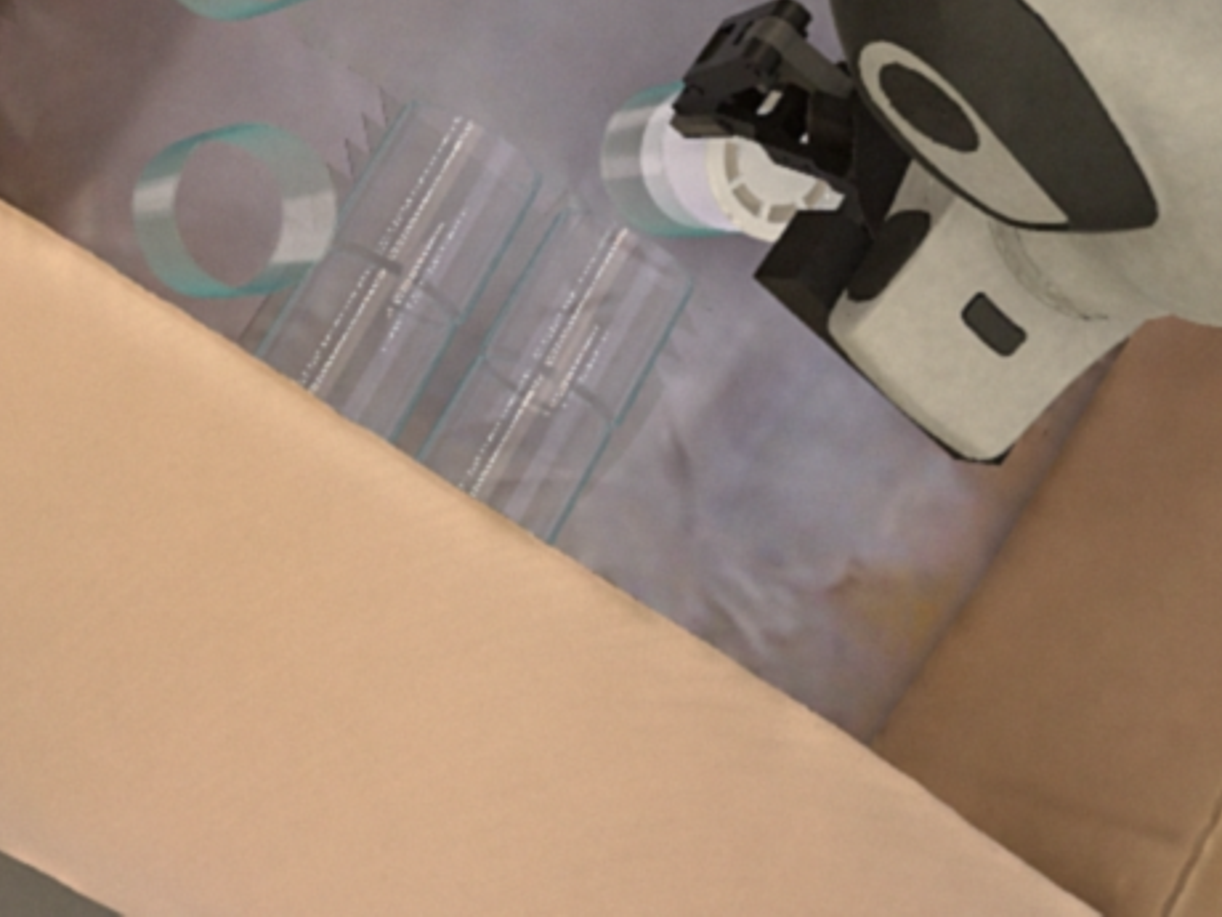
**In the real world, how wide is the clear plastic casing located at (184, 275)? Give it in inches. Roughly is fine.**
3 inches

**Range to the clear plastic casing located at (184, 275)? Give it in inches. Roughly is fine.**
44 inches

